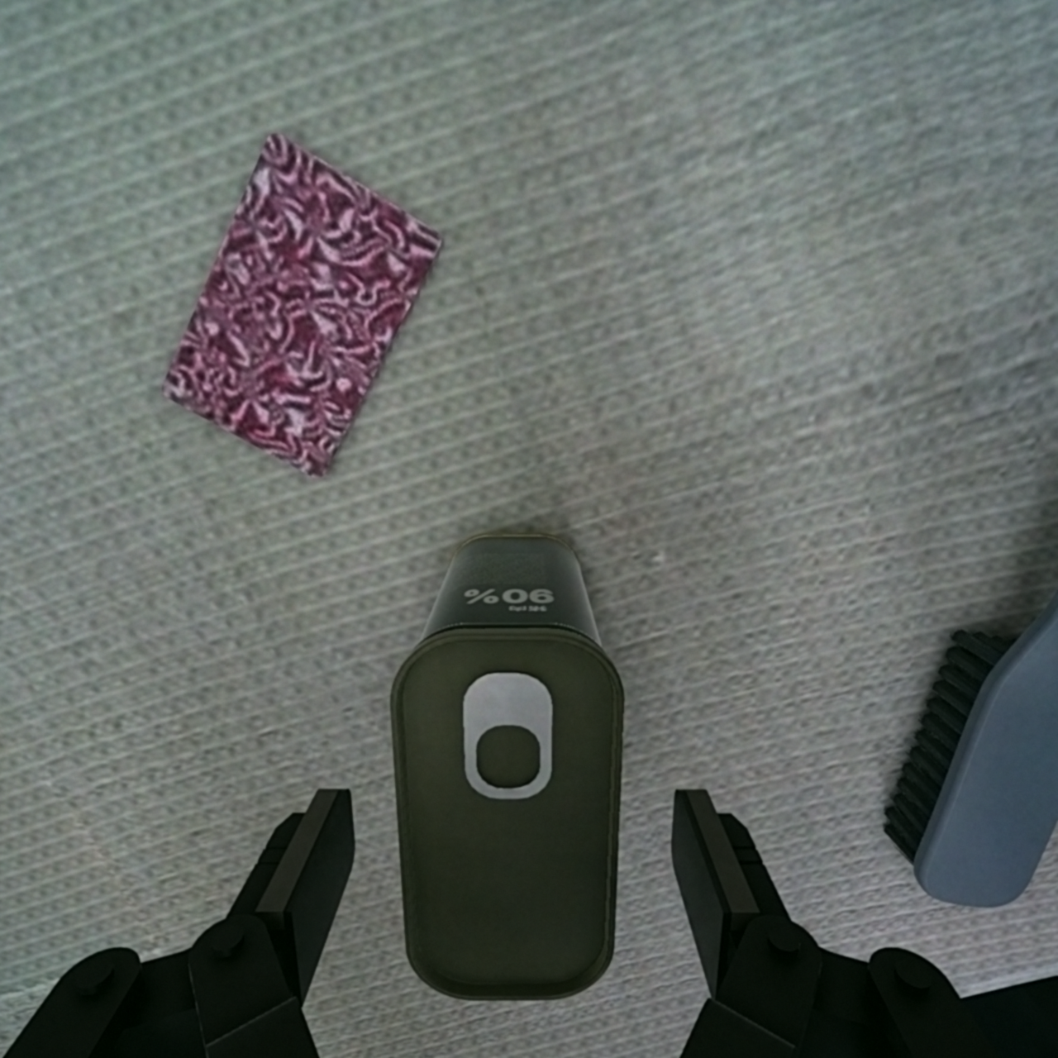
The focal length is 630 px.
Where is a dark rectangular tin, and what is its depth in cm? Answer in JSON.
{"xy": [554, 707], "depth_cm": 13.9}
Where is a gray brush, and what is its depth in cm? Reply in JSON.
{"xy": [988, 750], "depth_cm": 20.7}
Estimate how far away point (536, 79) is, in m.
0.185
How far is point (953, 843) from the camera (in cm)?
21.6
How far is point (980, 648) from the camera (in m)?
0.216
